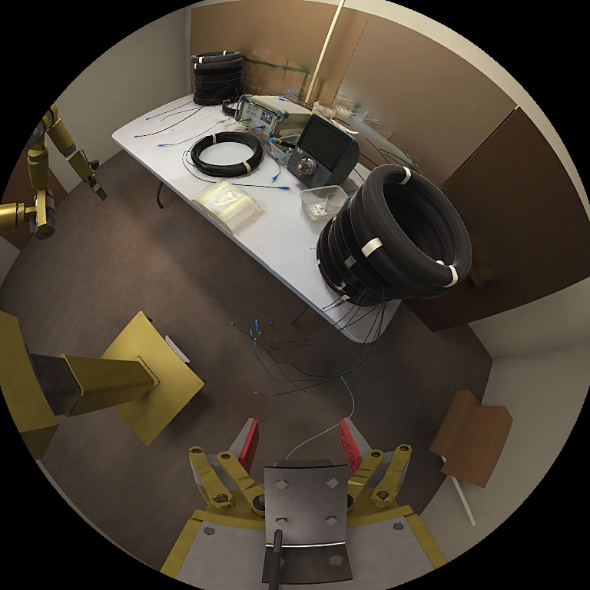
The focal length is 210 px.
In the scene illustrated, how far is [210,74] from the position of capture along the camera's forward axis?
2.151 ft

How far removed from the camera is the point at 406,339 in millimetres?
1480

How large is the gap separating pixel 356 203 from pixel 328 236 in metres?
0.205

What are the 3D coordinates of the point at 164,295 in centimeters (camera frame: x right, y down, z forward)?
(-85.3, 0.2, 120.5)

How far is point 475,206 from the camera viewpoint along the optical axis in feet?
2.259

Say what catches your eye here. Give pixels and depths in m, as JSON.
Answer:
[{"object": "black cable coil", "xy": [237, 170], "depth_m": 0.685}, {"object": "dark grey machine", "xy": [326, 167], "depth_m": 0.655}, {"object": "beige electronic test instrument", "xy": [263, 115], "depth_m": 0.688}]

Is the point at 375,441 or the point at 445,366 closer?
the point at 375,441

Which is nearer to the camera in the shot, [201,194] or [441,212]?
[441,212]

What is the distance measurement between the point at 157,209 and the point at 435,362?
8.651 feet

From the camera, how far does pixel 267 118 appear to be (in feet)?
2.265

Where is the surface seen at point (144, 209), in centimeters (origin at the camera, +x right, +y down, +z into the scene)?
(-123.8, -70.6, 134.8)

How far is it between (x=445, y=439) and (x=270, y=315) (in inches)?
69.77

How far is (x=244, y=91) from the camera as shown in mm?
942

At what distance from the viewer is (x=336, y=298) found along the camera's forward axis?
2.109 feet

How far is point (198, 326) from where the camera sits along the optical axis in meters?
1.203

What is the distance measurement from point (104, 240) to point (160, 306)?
2.803 ft

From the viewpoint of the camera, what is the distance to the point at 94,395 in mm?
372

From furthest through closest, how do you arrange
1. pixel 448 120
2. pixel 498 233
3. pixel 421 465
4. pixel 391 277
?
1. pixel 421 465
2. pixel 498 233
3. pixel 448 120
4. pixel 391 277
